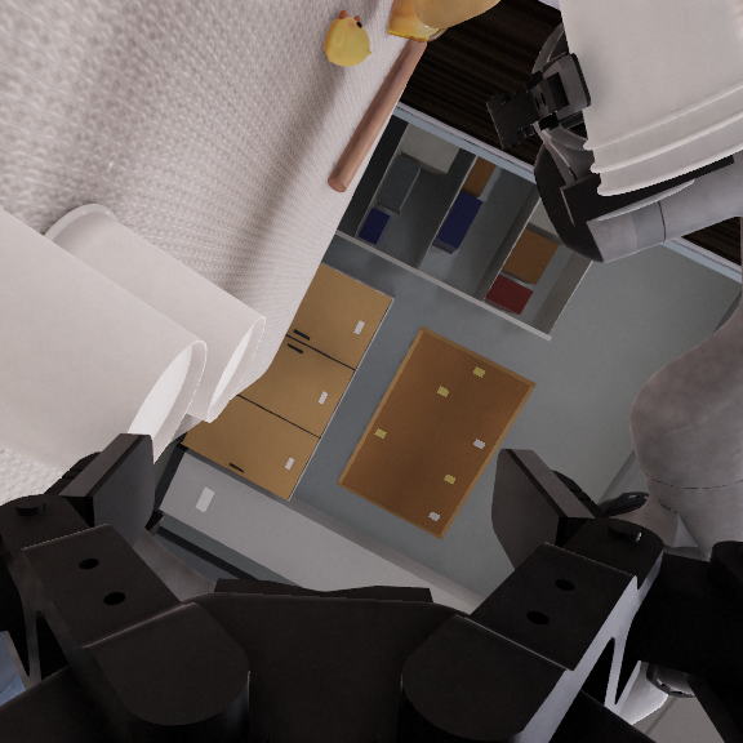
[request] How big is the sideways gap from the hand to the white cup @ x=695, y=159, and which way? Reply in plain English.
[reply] Lining my fingers up with the white cup @ x=695, y=159 takes a sideways move of 143 mm right.
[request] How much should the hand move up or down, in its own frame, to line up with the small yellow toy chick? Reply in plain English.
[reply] The up/down offset of the small yellow toy chick from the tool axis, in the tool frame, is 189 mm up.
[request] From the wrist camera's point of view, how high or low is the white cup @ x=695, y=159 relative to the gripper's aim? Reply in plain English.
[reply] To bring the jaws onto the white cup @ x=695, y=159 vertically in the wrist view, the gripper should travel 86 mm up.
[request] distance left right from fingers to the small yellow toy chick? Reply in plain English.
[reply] The arm's lateral step to align the jaws with the small yellow toy chick is 13 mm right.
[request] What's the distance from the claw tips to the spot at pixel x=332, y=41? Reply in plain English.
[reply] The spot at pixel x=332, y=41 lies roughly 390 mm from the fingertips.
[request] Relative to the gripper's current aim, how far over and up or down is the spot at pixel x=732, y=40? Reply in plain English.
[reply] Aiming the tool tip at the spot at pixel x=732, y=40 without moving forward requires 148 mm right and 127 mm up.
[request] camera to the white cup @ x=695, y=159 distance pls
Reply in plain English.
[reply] In camera coordinates, the white cup @ x=695, y=159 has a depth of 224 mm.
